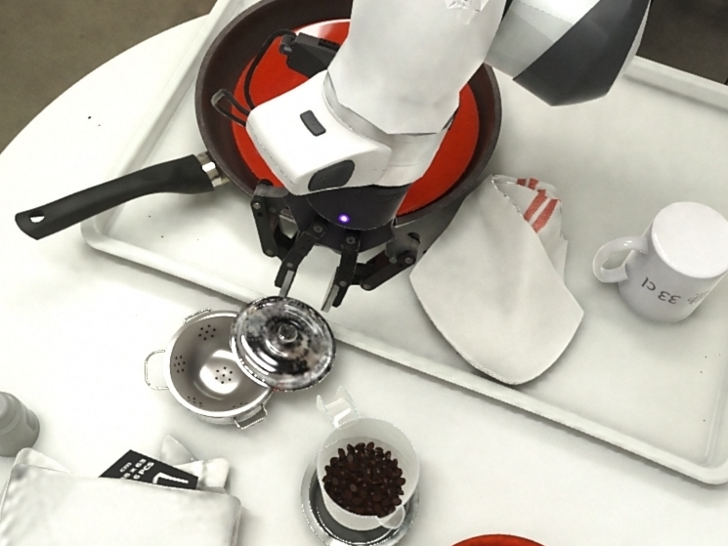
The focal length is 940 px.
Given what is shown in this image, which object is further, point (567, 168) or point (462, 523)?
point (567, 168)

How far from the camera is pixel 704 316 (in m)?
0.933

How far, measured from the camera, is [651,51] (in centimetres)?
203.9

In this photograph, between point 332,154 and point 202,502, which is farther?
point 202,502

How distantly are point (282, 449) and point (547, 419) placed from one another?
24.6cm

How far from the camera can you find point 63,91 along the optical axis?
6.162 ft

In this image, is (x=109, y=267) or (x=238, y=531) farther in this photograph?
(x=109, y=267)

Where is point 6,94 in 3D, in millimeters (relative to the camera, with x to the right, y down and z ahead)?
(-705, -353, 1865)

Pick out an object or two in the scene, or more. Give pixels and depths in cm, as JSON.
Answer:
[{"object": "white towel", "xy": [493, 323], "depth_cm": 88.6}, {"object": "domed lid", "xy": [279, 325], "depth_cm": 84.1}, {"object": "white mug", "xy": [675, 253], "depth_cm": 84.8}, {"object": "clear cup", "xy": [348, 427], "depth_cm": 78.2}, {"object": "steel colander", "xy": [196, 380], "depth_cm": 85.4}]

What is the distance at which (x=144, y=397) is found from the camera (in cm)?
85.8

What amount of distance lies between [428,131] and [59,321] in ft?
1.496

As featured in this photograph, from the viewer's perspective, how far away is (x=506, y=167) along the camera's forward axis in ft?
3.277

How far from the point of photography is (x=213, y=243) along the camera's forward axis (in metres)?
0.932

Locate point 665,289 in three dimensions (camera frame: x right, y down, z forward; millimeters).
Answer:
(279, 15, 872)

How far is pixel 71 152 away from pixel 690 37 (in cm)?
154.4

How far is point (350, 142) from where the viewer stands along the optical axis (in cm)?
59.1

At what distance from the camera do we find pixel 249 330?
0.829m

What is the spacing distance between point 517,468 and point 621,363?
0.492 ft
